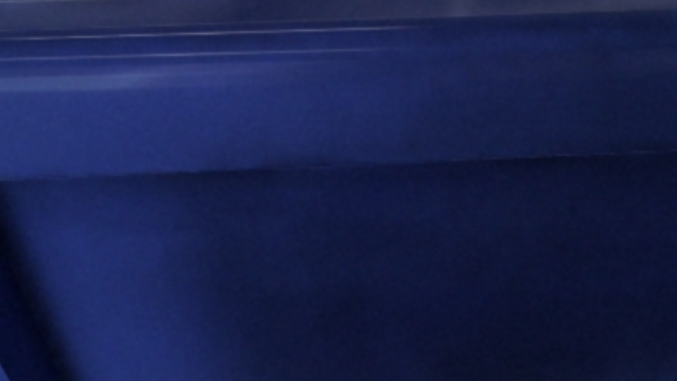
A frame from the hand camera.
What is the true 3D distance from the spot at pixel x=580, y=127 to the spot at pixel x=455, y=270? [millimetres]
34 millimeters

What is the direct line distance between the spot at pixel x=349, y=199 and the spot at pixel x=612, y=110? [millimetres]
33 millimeters

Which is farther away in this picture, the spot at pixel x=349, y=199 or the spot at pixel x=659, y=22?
the spot at pixel x=349, y=199

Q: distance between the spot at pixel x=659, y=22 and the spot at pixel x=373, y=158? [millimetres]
29 millimeters

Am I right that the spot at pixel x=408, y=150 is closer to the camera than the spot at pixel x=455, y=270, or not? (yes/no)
yes

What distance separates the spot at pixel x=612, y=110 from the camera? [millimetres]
60 millimeters

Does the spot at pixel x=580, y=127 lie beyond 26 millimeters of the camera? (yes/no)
yes

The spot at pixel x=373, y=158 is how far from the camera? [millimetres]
61 millimeters

